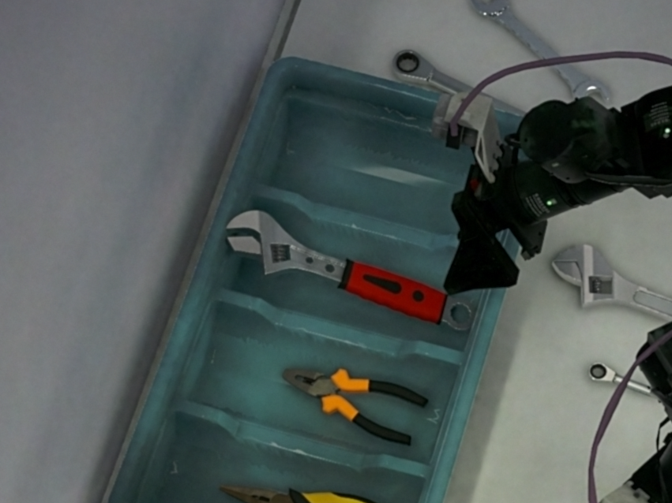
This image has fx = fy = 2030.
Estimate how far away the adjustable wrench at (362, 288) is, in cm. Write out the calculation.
Actual size: about 25.7 cm
Opposite edges: (225, 229), (463, 332)
Apparent size = sqrt((463 - 225)^2 + (332 - 229)^2) = 259 px
Depth = focal length * actual size / apparent size = 2030 * 25.7 / 259 = 201.4 cm
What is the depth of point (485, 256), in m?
1.838
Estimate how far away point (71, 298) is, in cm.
169.0
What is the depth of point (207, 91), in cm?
196.5
